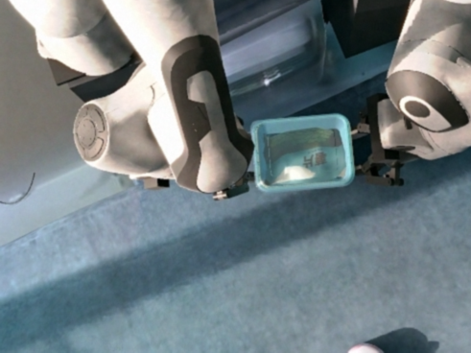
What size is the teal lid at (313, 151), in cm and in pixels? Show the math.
Actual size ≈ 14.7 cm
Opposite edges: (253, 157), (351, 148)
Size in pixels = √((351 - 253)² + (157 - 148)²) = 98 px
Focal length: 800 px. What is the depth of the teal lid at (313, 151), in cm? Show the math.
Distance from the camera = focal length × actual size / size in pixels = 800 × 14.7 / 98 = 120.0 cm
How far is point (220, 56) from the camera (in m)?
0.790
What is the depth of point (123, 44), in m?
1.237
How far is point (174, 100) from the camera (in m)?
0.799
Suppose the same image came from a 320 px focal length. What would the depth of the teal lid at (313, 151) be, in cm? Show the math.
Distance from the camera = focal length × actual size / size in pixels = 320 × 14.7 / 98 = 48.0 cm
